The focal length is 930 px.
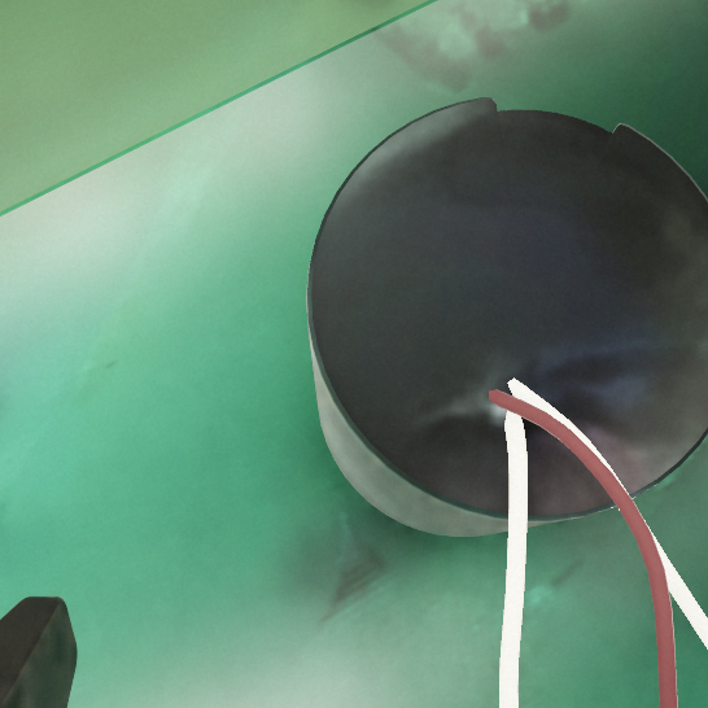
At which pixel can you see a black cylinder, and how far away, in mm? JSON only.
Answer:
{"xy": [537, 305], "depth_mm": 156}

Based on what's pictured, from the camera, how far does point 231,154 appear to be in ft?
0.880

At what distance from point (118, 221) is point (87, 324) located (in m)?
0.031

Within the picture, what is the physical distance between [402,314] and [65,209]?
144 mm

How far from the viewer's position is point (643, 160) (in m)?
0.162

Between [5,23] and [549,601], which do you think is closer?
[549,601]

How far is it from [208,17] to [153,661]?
19.6cm

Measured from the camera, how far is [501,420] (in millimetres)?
152

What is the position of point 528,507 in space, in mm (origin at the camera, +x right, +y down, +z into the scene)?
(28, 25, 149)

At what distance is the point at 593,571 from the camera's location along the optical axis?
0.802 ft

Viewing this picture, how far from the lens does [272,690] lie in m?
0.238

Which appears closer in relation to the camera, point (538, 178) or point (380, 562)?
point (538, 178)

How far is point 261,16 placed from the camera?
300 mm

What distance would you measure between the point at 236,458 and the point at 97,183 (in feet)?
0.289

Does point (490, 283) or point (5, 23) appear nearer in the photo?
point (490, 283)

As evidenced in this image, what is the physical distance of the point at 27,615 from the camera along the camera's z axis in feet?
0.331

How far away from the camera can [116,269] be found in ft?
0.855

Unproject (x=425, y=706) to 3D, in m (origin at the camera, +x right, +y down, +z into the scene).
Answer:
(0.018, 0.090, 0.237)
